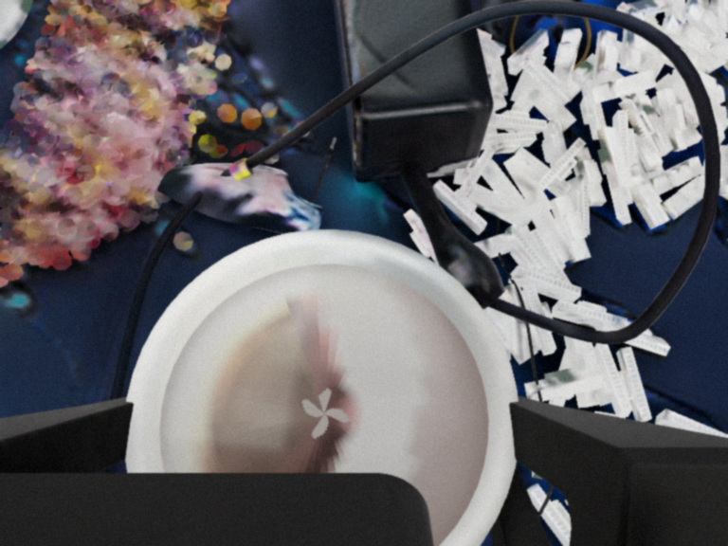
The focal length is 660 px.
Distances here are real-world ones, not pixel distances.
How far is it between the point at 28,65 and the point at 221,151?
0.11m

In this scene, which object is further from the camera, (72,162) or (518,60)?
(518,60)

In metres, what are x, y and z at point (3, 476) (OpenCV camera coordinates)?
(-0.039, 0.022, 0.070)

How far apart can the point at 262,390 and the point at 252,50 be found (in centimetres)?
25.3

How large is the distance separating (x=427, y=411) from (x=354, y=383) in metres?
0.01

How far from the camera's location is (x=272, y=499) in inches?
2.68

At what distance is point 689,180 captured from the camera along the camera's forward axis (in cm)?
31.0

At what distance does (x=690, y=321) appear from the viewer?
0.925 ft

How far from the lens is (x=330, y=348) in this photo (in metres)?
0.13

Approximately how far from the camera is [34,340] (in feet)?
0.91

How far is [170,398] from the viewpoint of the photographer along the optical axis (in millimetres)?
129

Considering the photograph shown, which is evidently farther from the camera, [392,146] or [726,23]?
[726,23]

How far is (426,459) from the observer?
0.408 feet

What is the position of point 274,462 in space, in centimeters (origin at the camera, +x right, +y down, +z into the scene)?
(-1.7, 3.6, 12.4)

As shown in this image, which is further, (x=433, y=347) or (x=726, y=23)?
(x=726, y=23)

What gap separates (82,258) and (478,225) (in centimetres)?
17.4

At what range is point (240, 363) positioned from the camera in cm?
13.2
